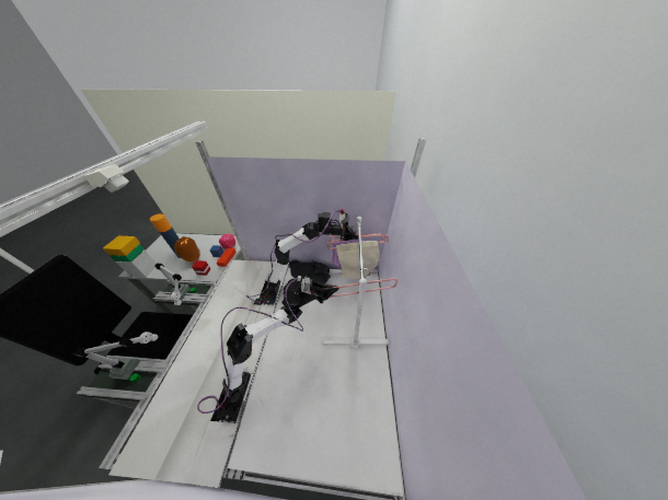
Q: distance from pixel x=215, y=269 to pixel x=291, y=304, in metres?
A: ~1.06 metres
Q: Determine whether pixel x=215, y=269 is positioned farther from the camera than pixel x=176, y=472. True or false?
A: true
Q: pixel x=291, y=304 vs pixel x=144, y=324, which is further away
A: pixel x=144, y=324
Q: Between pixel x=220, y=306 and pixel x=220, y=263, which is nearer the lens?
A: pixel x=220, y=306
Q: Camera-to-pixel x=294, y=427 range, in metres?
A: ~0.91 metres
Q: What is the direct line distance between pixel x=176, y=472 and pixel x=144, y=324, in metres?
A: ~1.15 metres
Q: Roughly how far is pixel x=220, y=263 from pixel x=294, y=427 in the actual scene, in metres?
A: ~1.20 metres
